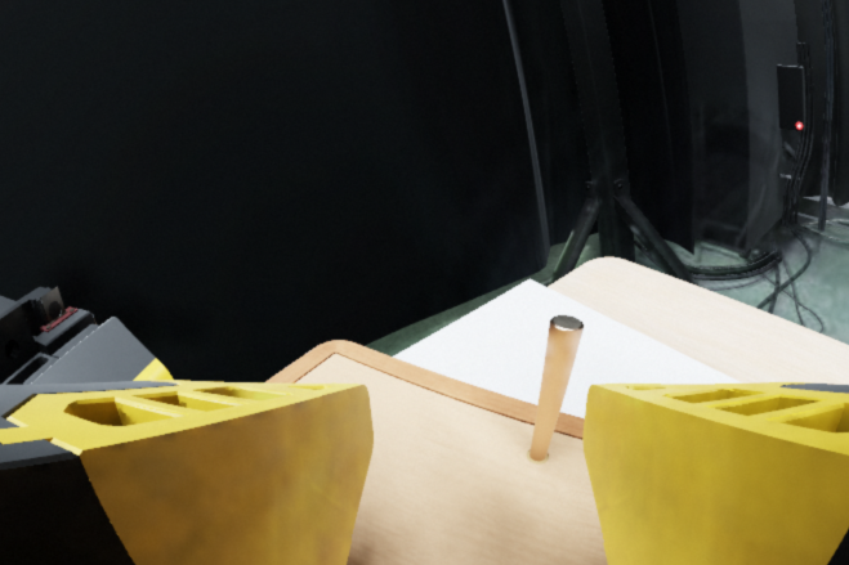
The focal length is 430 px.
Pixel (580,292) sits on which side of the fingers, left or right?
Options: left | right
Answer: right
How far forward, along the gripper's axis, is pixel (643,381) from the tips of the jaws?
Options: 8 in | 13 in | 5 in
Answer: 5 in
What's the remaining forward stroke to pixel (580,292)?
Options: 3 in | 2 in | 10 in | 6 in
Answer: 10 in
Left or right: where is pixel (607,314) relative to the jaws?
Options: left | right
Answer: right
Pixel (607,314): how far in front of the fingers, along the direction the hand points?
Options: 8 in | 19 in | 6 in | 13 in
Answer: 8 in
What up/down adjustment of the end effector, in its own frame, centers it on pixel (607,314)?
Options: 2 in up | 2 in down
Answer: 2 in down
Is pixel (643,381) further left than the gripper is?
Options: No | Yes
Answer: No
